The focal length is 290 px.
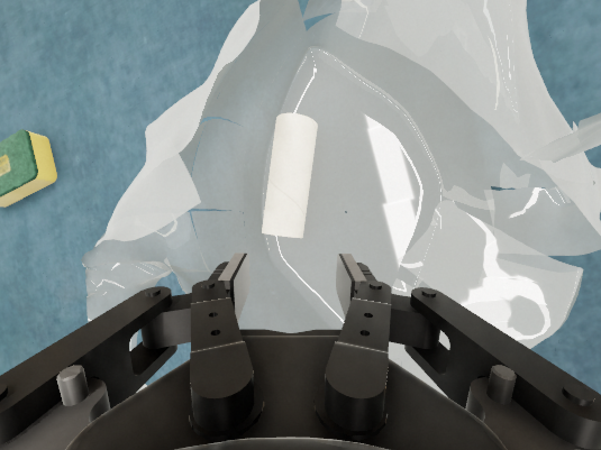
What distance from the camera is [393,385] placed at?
0.214 ft

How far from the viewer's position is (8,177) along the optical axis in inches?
14.54

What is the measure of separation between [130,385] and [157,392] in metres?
0.035

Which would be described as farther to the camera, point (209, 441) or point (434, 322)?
point (434, 322)

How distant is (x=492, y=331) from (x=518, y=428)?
2.7 cm

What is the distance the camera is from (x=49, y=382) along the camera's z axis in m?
0.064

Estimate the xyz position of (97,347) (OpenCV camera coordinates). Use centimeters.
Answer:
(-5.4, 3.3, 7.6)

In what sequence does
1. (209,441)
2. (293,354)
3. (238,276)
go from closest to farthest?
(209,441)
(293,354)
(238,276)

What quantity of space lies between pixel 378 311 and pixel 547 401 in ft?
0.132

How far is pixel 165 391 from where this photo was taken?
6.3 cm

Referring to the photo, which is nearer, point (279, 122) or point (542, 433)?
point (542, 433)

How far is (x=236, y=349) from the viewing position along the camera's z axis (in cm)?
6.4

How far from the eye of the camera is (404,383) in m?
0.066

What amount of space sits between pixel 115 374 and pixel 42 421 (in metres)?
0.020

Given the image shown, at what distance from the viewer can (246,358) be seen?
61 mm

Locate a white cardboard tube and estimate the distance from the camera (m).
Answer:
(299,165), 0.258 m

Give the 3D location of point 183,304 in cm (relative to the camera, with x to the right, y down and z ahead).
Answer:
(-4.3, 3.0, 10.7)

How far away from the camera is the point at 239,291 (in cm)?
13.1
